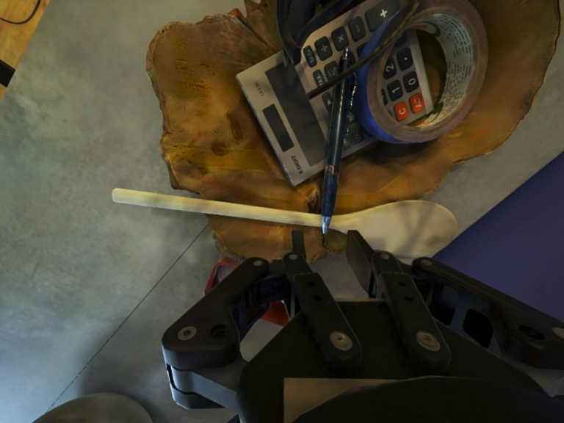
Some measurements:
Q1. Would you say the spot at (48, 266) or the blue pen located at (344, 90) is farther from the camera? Reply in plain English.
A1. Measured from the camera, the farther of the spot at (48, 266) and the blue pen located at (344, 90) is the spot at (48, 266).

Q2. which is nearer, the spot at (501, 174) or the black glasses located at (292, 30)
Reply in plain English.
A2. The spot at (501, 174) and the black glasses located at (292, 30) differ in depth, and the closer of them is the black glasses located at (292, 30).

Q3. What distance separates the spot at (458, 147) from the camera? Reply in plain English.
A3. From the lens, the spot at (458, 147) is about 20.1 cm away.

Q4. What's the length of the vector from the blue pen located at (344, 90) to the spot at (458, 147)? Reply in plain English.
A4. The 3D distance between the blue pen located at (344, 90) and the spot at (458, 147) comes to 11.3 cm.

Q5. Report the depth value at the spot at (230, 134). Reply in plain English.
A5. From the lens, the spot at (230, 134) is about 20.4 cm away.

